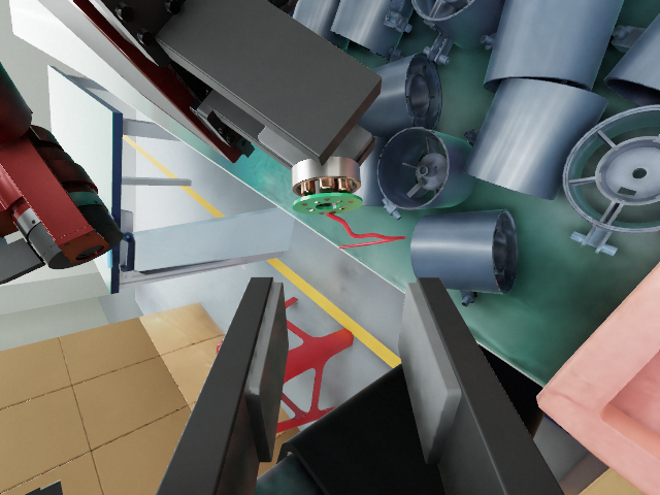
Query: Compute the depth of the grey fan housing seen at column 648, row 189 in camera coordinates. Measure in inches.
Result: 5.8 inches
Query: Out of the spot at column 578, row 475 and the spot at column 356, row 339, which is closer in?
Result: The spot at column 578, row 475
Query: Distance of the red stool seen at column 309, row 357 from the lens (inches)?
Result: 46.2 inches
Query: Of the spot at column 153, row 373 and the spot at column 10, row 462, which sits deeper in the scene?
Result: The spot at column 153, row 373
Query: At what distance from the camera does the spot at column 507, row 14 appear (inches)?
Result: 6.6 inches
